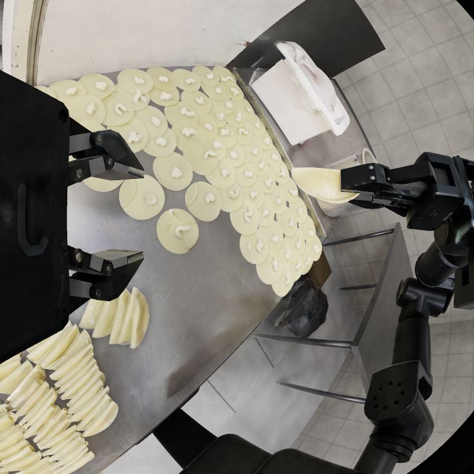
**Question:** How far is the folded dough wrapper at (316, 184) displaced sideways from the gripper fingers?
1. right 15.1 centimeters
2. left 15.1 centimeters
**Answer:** 1.

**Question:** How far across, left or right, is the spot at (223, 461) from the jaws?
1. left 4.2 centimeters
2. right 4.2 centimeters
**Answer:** 2.

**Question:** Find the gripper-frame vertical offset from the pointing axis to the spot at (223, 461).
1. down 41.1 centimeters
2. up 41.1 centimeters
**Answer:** 1.

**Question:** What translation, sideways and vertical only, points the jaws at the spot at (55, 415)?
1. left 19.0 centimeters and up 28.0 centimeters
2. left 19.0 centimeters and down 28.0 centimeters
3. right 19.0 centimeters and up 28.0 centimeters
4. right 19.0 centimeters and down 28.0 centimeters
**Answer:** 2.

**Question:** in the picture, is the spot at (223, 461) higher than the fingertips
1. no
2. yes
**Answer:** 1.

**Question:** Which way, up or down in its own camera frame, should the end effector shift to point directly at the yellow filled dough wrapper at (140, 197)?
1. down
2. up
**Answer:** 2.

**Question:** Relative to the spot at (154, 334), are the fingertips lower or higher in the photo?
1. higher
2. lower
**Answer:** 1.

